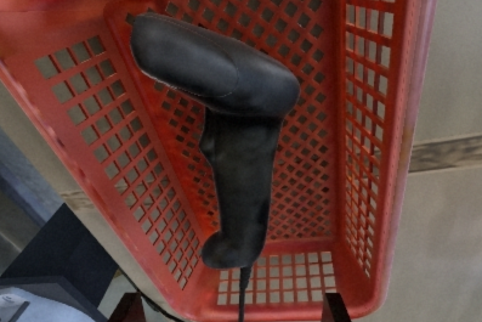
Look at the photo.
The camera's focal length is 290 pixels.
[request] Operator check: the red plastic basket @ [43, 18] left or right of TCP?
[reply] Left
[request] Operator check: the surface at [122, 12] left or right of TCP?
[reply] Left
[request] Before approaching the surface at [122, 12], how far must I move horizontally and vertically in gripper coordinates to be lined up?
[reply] Left 6.9 cm, then up 13.7 cm
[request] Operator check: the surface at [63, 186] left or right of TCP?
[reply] Left
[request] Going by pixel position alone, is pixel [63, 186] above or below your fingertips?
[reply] Above
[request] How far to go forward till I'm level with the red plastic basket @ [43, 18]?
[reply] 4.4 cm
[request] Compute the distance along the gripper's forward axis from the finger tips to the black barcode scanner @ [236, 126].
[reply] 4.5 cm
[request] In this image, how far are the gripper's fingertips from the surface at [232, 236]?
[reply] 5.7 cm
